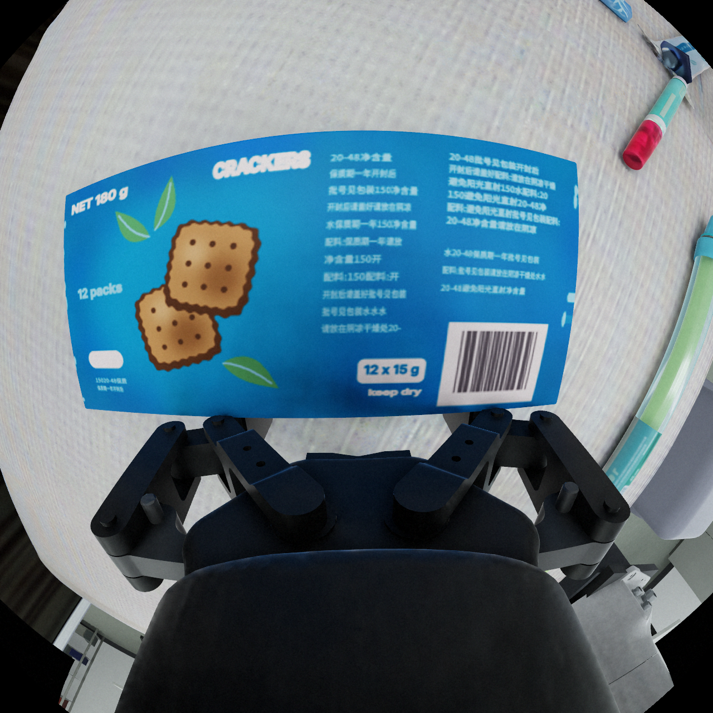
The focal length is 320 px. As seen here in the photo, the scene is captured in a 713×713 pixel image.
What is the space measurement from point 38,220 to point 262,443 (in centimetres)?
24.5

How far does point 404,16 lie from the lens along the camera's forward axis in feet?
0.33

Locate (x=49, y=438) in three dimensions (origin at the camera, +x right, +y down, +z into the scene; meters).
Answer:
(-0.282, 0.075, 0.185)

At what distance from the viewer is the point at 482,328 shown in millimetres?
100

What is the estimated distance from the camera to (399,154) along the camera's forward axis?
0.08m

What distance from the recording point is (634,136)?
0.355ft

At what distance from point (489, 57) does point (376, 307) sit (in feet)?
0.55

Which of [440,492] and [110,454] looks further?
[110,454]

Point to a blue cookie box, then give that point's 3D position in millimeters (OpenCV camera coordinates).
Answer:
(356, 240), at (0, -35, 91)

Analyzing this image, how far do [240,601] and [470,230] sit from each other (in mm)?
104

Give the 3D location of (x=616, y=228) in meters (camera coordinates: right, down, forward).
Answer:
(0.161, -0.080, 0.137)

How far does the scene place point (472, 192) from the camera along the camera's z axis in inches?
3.39

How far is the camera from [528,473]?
98 millimetres

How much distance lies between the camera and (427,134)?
8.0 centimetres

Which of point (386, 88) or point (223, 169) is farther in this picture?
point (386, 88)

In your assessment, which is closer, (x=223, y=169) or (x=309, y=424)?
(x=223, y=169)

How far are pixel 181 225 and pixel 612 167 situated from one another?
0.23 m

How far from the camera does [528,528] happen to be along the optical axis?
0.06m
